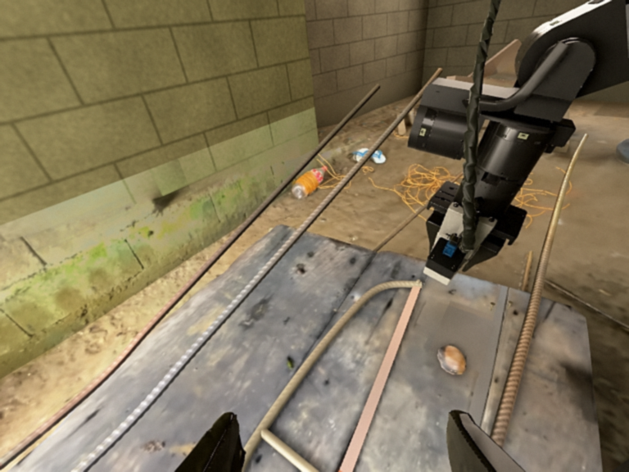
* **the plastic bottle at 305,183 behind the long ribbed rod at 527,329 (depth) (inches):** 54.2
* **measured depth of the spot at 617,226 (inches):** 51.3
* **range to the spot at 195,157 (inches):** 53.1
